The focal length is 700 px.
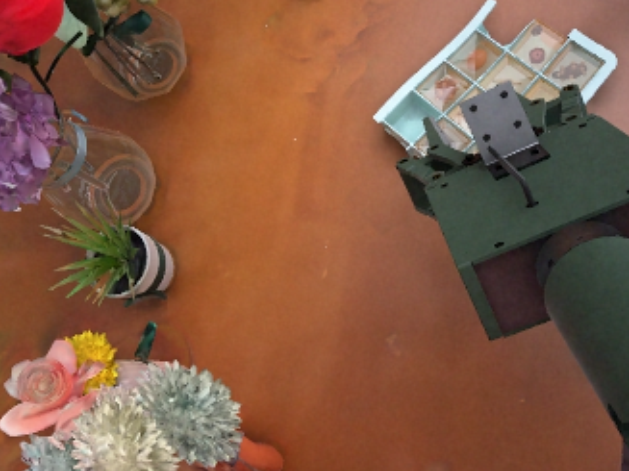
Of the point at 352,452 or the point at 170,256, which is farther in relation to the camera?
the point at 170,256

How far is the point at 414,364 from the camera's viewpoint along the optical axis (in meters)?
0.523

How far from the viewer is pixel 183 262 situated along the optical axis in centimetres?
59.3

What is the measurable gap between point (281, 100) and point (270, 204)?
93mm

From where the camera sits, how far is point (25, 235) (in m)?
0.645

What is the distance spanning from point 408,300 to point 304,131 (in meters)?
0.168

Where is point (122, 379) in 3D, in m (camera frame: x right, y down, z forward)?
(-0.129, 0.097, 0.464)

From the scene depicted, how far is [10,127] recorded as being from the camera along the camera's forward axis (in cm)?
37.4

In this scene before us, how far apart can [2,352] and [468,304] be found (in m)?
0.414

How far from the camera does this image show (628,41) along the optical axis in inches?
20.80

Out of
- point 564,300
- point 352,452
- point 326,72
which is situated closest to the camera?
point 564,300

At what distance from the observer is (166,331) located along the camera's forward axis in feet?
1.918

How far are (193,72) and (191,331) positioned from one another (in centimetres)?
23.6

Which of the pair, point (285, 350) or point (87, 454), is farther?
point (285, 350)

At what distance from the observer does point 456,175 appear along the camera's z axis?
35.9cm

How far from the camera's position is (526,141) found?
1.130 ft

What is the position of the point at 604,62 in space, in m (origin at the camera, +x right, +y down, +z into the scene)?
(0.209, -0.125, 0.506)

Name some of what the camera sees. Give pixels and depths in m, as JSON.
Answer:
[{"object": "white pot", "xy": [127, 270], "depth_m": 0.536}, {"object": "light blue tray", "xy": [406, 120], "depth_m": 0.559}]
